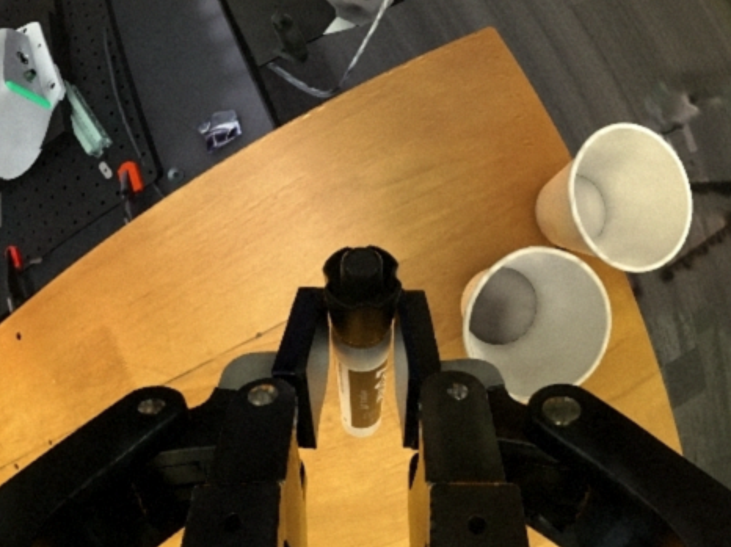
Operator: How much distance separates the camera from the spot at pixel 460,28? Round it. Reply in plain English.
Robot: The spot at pixel 460,28 is at a depth of 117 cm.
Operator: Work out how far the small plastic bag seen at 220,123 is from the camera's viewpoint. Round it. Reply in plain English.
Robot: Along the camera's viewing axis, the small plastic bag seen at 220,123 is 46 cm out.
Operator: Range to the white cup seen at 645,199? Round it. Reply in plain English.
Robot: From where the picture was taken, the white cup seen at 645,199 is about 27 cm away.
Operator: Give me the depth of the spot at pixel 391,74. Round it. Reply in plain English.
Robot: Seen from the camera, the spot at pixel 391,74 lies at a depth of 34 cm.
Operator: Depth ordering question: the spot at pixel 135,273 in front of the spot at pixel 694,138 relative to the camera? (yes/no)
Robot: yes
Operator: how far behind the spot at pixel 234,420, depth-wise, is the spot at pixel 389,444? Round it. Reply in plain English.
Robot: The front-to-back separation from the spot at pixel 234,420 back to the spot at pixel 389,444 is 28 cm.
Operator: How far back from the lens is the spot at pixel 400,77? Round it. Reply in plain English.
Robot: Relative to the camera, the spot at pixel 400,77 sits at a depth of 34 cm.
